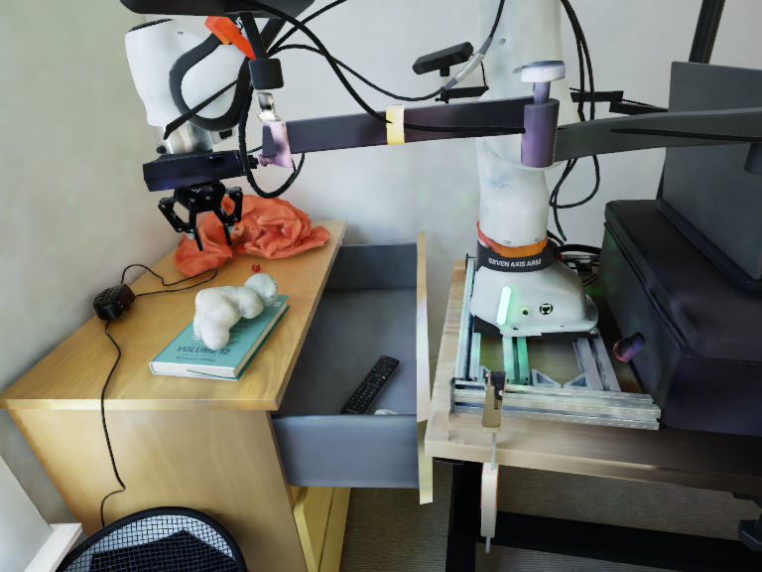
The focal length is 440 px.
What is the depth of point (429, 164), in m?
1.341
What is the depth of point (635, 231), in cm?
77.2
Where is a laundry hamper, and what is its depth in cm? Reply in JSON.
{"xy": [136, 515], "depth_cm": 82.6}
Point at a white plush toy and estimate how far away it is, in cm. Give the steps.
Position in the image: (264, 287)
Edge pixels: (194, 334), (262, 273)
Apparent size = sqrt((262 - 194)^2 + (334 - 273)^2) = 91 px
True size ≈ 17.0 cm
Depth = focal length * true size / apparent size = 440 * 17.0 / 91 = 82.2 cm
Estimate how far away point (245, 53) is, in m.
0.540
